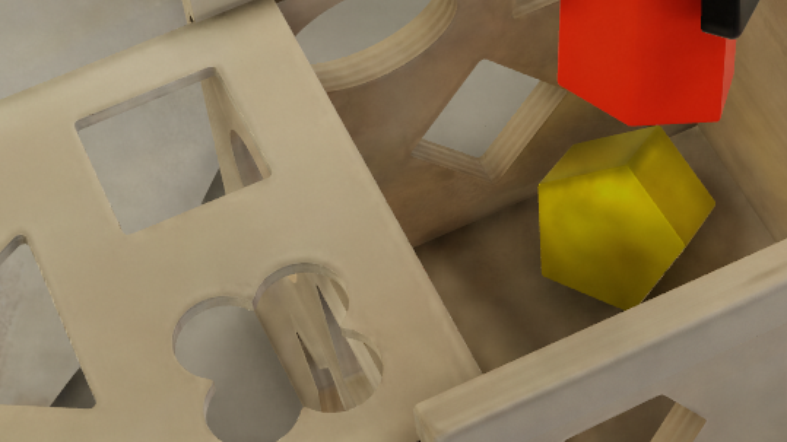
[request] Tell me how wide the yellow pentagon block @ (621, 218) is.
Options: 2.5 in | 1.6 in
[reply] 1.6 in
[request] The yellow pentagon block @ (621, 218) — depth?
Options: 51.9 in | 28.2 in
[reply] 28.2 in
